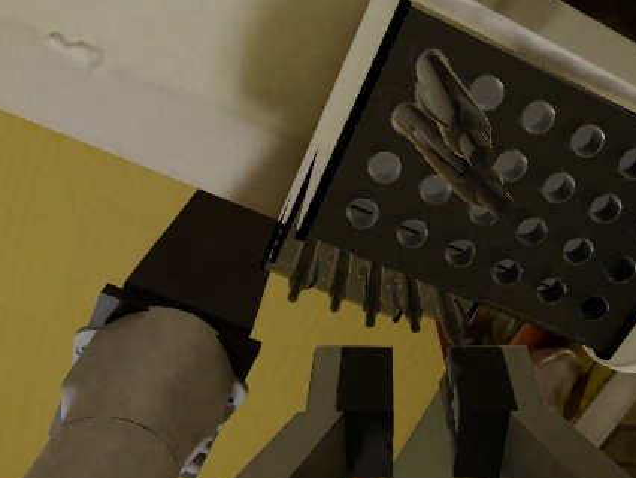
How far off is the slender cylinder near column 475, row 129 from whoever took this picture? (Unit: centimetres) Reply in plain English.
The slender cylinder near column 475, row 129 has a depth from the camera of 11.0 cm.

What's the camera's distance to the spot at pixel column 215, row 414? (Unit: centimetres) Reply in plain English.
By my estimate, the spot at pixel column 215, row 414 is 56.9 cm from the camera.

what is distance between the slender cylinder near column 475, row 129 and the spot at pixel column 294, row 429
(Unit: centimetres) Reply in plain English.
The distance of the slender cylinder near column 475, row 129 from the spot at pixel column 294, row 429 is about 6.6 cm.

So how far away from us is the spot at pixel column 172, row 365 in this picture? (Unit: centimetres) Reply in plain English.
The spot at pixel column 172, row 365 has a depth from the camera of 54.6 cm.

